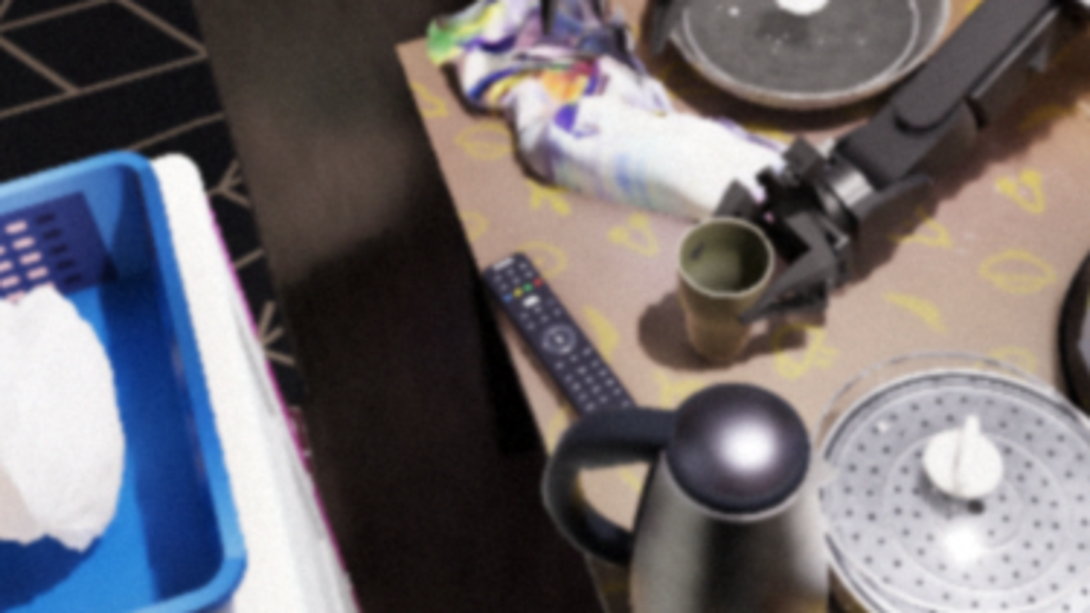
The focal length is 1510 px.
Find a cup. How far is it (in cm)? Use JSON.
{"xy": [736, 248], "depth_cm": 124.1}
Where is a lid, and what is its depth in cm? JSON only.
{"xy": [925, 463], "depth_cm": 111.5}
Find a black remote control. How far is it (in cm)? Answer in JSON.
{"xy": [553, 344], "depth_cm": 127.3}
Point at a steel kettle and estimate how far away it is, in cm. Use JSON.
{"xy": [731, 565], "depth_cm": 97.2}
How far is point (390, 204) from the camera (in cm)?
236.8
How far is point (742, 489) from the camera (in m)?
0.933
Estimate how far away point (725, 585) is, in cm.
98.8
